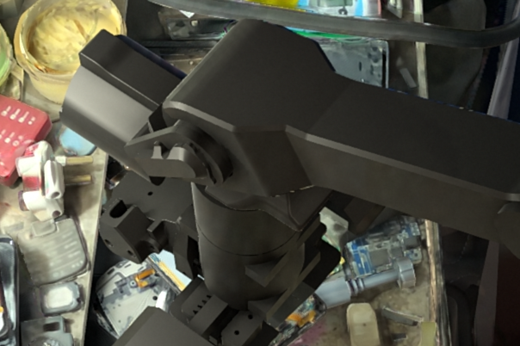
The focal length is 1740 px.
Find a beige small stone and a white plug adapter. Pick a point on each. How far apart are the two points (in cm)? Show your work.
Beige small stone: at (358, 330), depth ~ 108.2 cm
White plug adapter: at (48, 190), depth ~ 106.7 cm
Difference across the image ~ 21.0 cm
Depth difference = 108.2 - 106.7 = 1.5 cm
Straight-line distance = sqrt(difference across the image**2 + depth difference**2) = sqrt(21.0**2 + 1.5**2) = 21.1 cm
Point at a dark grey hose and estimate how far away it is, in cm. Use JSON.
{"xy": [403, 31], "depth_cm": 115.6}
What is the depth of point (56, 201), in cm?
108.4
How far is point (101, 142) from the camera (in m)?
0.895
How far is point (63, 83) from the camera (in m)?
1.110
